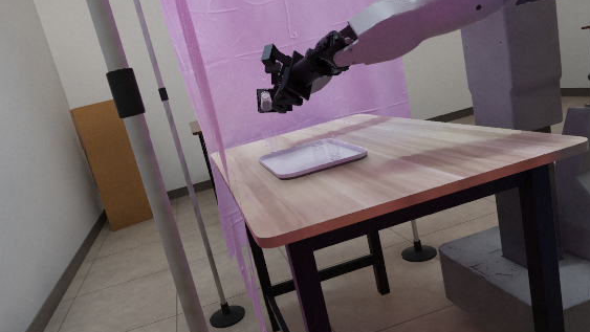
- measured depth of pixel 9,302: 1893 mm.
- range pixel 536,52 to pixel 494,137: 387 mm.
- pixel 581,168 distance from viewpoint: 1326 mm.
- camera depth of pixel 536,52: 1167 mm.
- distance from camera to pixel 31,229: 2343 mm.
- pixel 9,302–pixel 581,168 distance: 2285 mm.
- depth reading for pixel 494,137: 936 mm.
